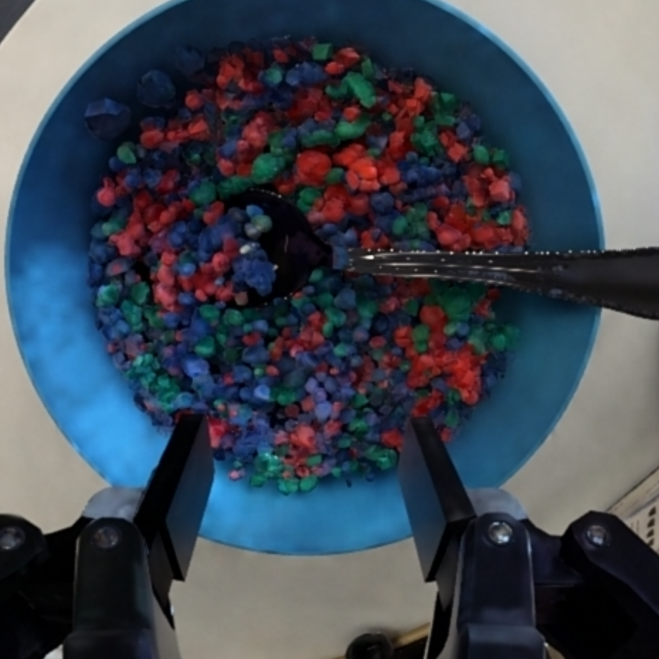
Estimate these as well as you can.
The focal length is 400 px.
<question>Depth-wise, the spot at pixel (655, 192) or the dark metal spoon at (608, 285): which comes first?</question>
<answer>dark metal spoon at (608, 285)</answer>
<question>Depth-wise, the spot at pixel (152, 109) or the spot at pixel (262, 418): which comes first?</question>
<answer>spot at pixel (152, 109)</answer>
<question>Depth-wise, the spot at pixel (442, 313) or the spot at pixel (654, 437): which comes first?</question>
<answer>spot at pixel (442, 313)</answer>
